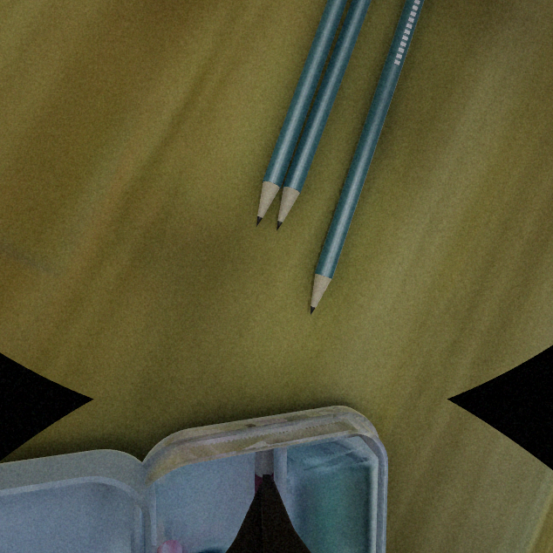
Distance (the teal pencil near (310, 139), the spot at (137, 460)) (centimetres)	12.7
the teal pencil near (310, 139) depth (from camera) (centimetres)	10.4
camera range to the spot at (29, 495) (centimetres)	9.1
